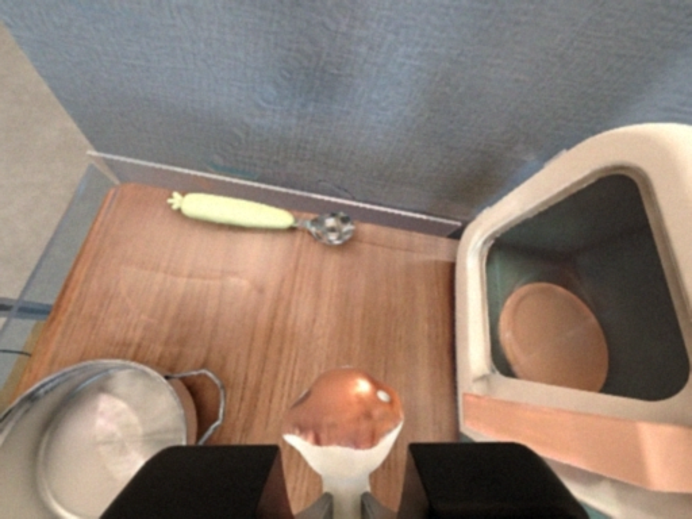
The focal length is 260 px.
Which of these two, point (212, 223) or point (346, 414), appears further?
point (212, 223)

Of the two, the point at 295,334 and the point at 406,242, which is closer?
the point at 295,334

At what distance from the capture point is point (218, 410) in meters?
0.178

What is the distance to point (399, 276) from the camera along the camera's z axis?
22.7 centimetres

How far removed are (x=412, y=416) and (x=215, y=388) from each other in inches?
5.65

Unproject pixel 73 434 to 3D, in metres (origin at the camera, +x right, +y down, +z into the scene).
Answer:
(-0.168, 0.108, 0.161)

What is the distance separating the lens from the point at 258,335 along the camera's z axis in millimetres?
196

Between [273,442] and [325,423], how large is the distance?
0.341 ft

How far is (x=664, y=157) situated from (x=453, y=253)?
0.149 m

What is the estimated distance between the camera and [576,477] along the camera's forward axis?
11.3cm

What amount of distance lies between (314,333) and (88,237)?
0.611ft

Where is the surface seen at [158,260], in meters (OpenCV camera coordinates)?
(-0.144, 0.001, 0.201)

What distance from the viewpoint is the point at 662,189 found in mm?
97

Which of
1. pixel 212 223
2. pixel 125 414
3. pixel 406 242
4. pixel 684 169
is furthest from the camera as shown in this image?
pixel 406 242

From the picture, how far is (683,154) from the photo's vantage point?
0.093 meters

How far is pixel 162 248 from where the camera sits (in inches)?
8.04

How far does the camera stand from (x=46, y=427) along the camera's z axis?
0.158 meters
